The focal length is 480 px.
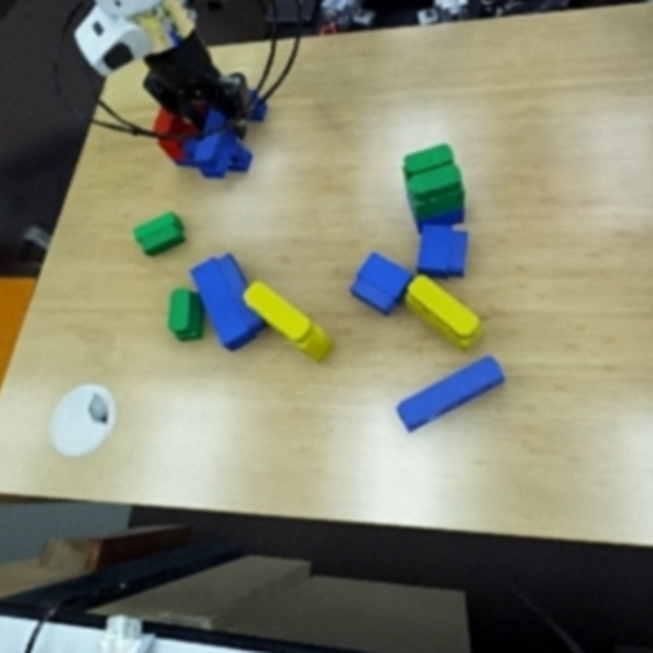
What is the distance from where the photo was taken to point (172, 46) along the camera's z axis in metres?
0.529

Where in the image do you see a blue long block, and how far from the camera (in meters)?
(459, 382), 0.524 meters

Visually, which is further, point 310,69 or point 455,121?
point 310,69

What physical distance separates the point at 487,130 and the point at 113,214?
1.946 ft

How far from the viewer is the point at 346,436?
57.9 centimetres

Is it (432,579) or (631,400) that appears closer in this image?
(631,400)

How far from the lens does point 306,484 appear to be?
0.574 meters

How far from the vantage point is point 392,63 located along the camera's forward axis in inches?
29.17

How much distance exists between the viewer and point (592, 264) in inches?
22.15

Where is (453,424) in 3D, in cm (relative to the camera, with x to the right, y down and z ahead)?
(15.1, 11.3, 55.0)

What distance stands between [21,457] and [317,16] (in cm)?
91.0

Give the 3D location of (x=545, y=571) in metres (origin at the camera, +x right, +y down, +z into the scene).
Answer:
(0.531, 0.586, 1.138)

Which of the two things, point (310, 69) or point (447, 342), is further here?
point (310, 69)

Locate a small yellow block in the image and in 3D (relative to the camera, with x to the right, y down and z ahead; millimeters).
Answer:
[449, 315], at (143, -13, 530)

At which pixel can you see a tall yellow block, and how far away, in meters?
(310,337), 0.546 meters

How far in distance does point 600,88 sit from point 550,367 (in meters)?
0.425

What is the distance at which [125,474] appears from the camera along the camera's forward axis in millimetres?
637

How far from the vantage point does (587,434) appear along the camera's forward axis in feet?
1.673

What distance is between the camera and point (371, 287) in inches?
23.49

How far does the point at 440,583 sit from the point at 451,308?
936 mm
